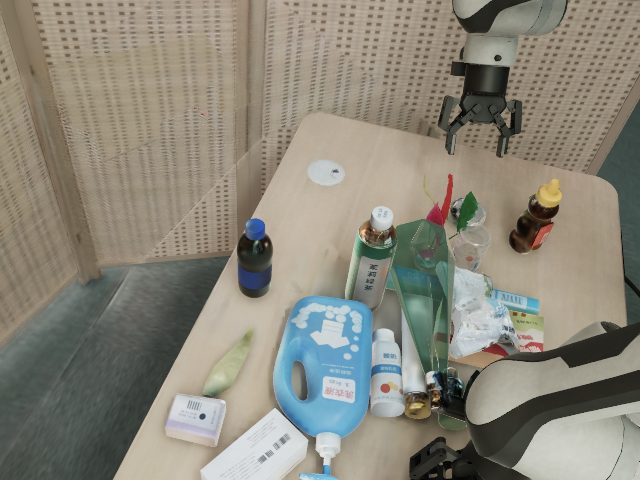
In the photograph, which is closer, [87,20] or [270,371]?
[270,371]

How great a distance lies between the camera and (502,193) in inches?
48.60

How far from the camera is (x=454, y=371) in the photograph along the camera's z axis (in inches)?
35.97

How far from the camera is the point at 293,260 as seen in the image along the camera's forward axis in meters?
1.072

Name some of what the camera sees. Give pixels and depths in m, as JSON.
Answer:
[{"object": "white box", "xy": [245, 459], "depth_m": 0.775}, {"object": "blue pump bottle", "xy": [336, 341], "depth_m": 0.898}, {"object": "small pack", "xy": [205, 420], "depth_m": 0.832}, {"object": "honey bottle", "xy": [533, 227], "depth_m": 1.078}, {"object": "dark green transparent spray bottle", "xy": [427, 255], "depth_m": 0.914}]

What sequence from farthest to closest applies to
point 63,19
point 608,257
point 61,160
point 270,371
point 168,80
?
point 61,160
point 168,80
point 63,19
point 608,257
point 270,371

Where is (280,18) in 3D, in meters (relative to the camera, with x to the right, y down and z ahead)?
(-0.086, -0.484, 1.340)

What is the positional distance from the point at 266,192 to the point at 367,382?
0.458 metres

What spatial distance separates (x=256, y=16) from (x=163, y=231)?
710 millimetres

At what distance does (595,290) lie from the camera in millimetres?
1086

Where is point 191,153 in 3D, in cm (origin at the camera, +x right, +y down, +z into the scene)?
(-33.1, -22.3, 158.0)

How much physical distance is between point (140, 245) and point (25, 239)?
33.9 cm

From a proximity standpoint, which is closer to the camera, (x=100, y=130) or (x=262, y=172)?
(x=100, y=130)

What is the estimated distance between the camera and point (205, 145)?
1570 millimetres

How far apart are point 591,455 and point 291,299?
579 mm

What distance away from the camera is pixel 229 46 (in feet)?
4.515

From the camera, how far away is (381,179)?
1231 millimetres

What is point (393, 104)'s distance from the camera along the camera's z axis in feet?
5.029
